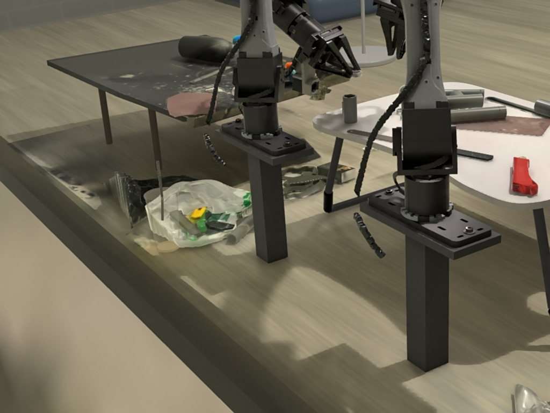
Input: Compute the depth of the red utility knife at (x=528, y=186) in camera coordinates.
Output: 1.39 m
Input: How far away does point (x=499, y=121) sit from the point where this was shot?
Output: 1.70 m
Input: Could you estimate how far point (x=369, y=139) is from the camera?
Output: 1.33 m
